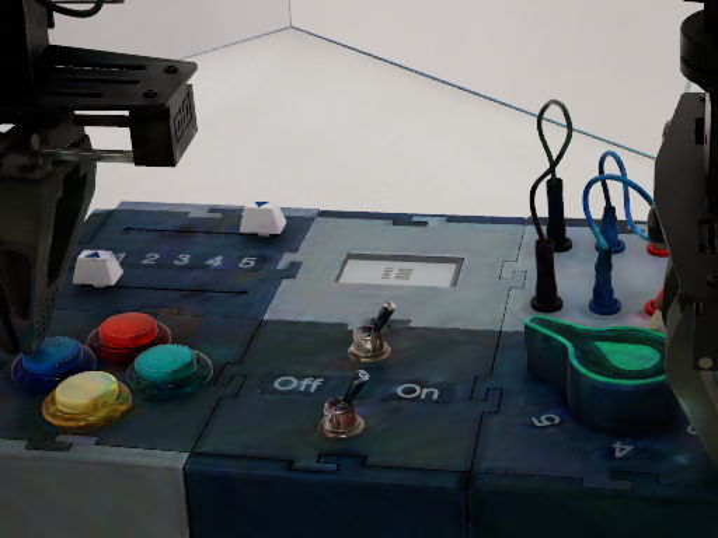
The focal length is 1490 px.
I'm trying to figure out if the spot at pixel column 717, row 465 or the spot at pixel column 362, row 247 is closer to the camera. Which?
The spot at pixel column 717, row 465.
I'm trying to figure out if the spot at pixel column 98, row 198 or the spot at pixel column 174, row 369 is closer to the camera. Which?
The spot at pixel column 174, row 369.
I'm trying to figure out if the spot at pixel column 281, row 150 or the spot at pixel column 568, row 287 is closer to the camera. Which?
The spot at pixel column 568, row 287.
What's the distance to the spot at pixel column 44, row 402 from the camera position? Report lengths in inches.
Approx. 22.3 inches.
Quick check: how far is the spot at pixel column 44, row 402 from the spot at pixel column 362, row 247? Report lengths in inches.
Approx. 6.9 inches.
